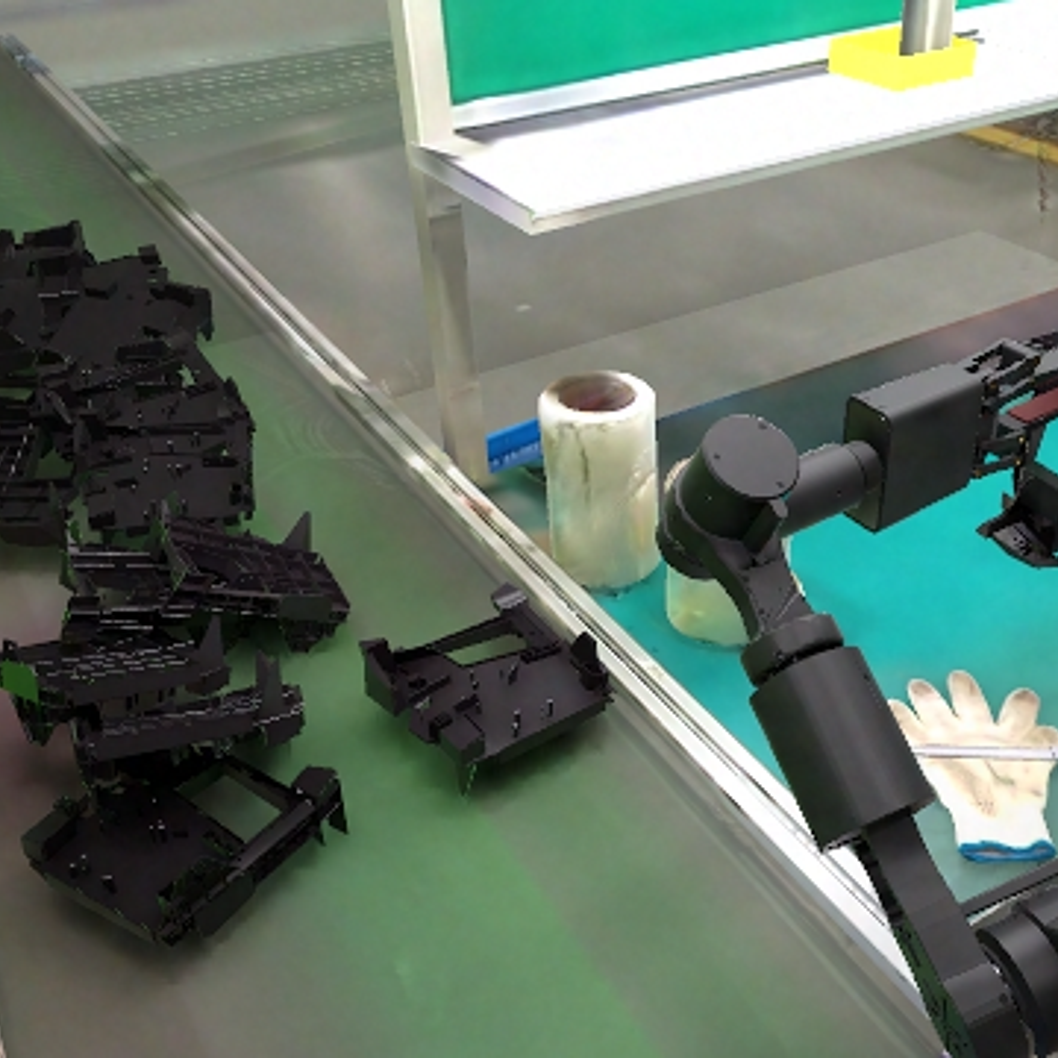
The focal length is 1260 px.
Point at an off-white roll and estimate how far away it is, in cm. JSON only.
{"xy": [618, 436], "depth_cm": 121.1}
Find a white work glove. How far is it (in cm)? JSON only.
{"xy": [974, 786], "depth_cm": 105.4}
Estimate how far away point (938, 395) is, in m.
0.861
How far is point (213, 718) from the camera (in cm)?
94.9
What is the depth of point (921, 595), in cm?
128.9
